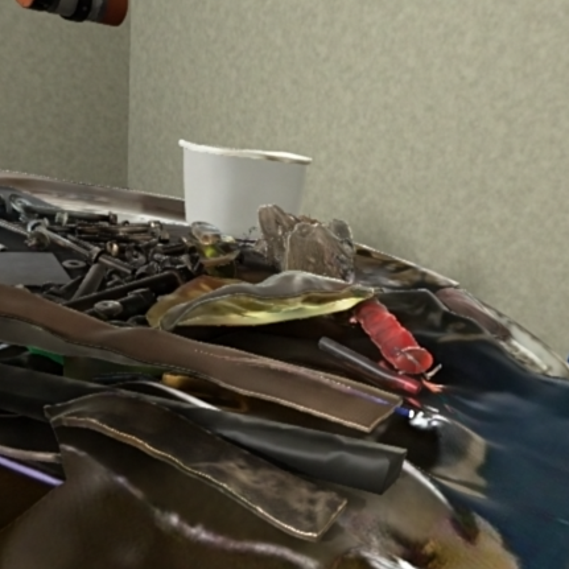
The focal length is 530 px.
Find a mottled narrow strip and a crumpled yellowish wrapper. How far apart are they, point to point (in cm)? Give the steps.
Mottled narrow strip: pixel (280, 491), depth ≈ 15.2 cm
Crumpled yellowish wrapper: pixel (243, 304), depth ≈ 28.7 cm
Gap in the image plane ≈ 7.7 cm
Depth gap = 28.7 − 15.2 = 13.5 cm
Straight-line distance = √(gap in the image plane² + depth gap²) = √(7.7² + 13.5²) = 15.5 cm
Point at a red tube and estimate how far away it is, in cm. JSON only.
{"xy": [405, 355], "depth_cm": 22.9}
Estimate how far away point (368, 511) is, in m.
0.16
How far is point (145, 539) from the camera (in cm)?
14.4
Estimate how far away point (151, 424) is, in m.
0.16
